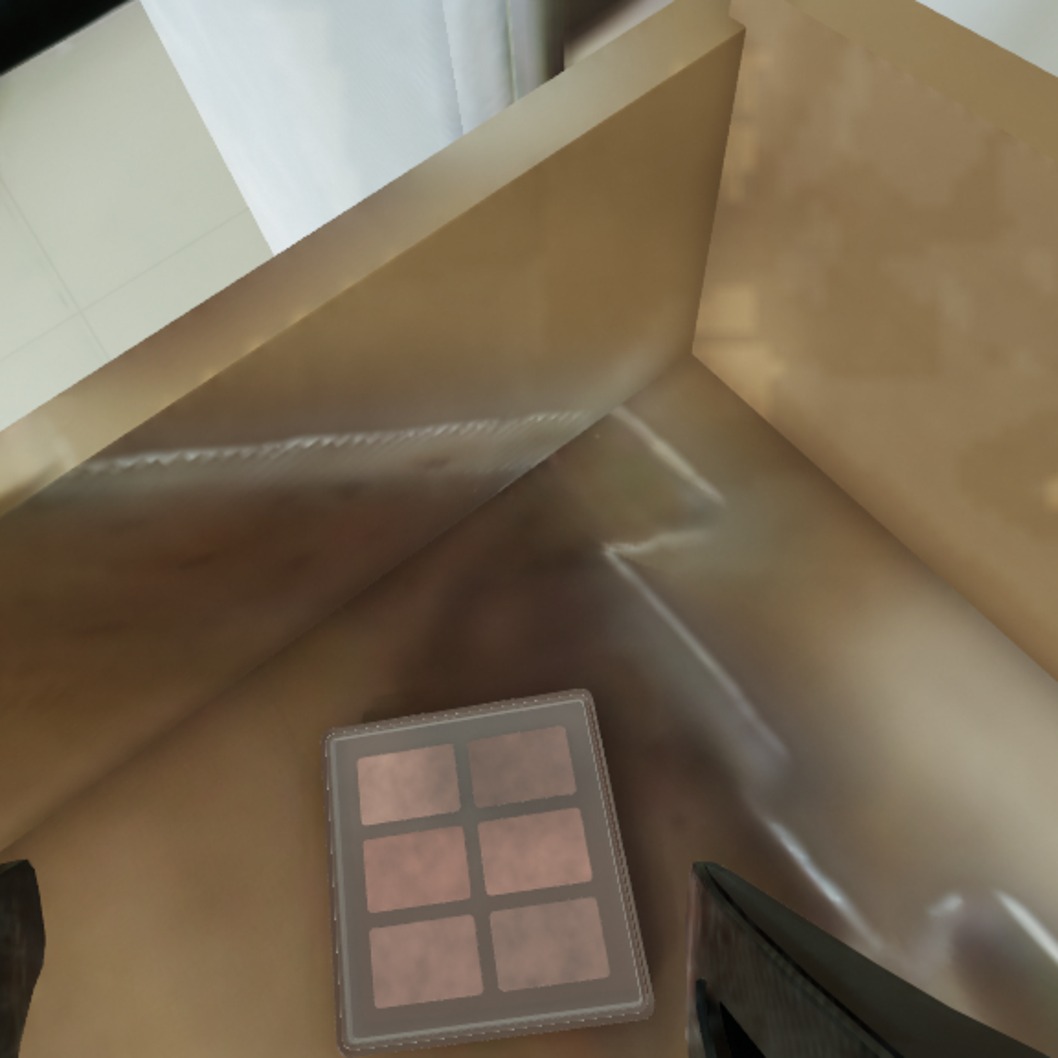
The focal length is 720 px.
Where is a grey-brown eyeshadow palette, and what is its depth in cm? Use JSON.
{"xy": [498, 864], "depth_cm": 13.6}
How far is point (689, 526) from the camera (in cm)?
17.0
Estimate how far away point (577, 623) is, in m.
0.165
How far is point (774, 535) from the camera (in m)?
0.167
